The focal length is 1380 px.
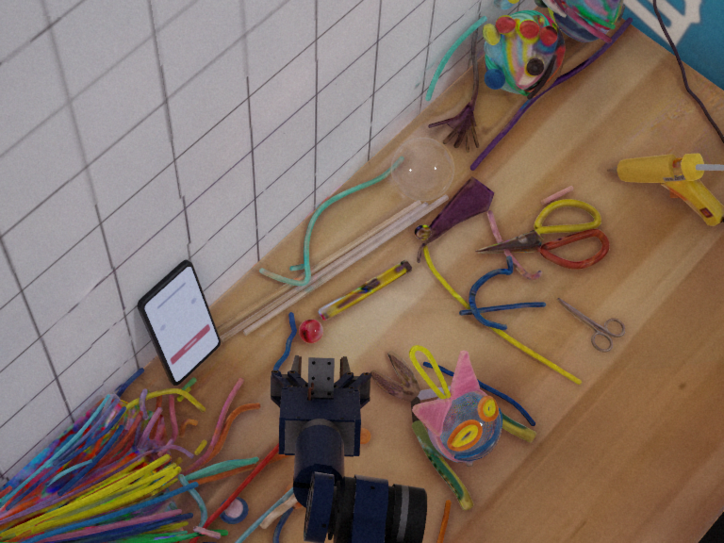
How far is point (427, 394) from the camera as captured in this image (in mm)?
1617

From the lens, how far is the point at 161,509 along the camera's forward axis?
1541 mm

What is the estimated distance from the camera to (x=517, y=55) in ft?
5.73

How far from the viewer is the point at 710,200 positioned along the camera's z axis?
172.2 centimetres

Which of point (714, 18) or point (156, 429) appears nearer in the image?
point (156, 429)

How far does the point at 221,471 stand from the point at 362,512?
374 mm

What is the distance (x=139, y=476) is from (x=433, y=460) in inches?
13.03

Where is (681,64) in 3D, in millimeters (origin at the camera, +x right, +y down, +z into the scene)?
(426, -276, 1843)

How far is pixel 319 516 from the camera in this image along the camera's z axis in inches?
47.55

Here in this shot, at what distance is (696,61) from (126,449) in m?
0.92

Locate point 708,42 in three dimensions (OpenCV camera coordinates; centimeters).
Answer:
(45.8, -30.3, 182.8)

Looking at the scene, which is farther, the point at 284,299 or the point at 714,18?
the point at 714,18

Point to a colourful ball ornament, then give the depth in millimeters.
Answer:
(535, 66), 1743 millimeters

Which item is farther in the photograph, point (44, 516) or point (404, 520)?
point (44, 516)

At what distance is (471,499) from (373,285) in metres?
0.29

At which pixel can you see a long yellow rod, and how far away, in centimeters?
(574, 378), 164.0 centimeters

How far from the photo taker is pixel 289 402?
1.41 m

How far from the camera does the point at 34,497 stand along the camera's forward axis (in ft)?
4.97

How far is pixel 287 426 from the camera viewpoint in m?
1.37

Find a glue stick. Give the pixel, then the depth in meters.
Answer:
(277,310), 1.660 meters
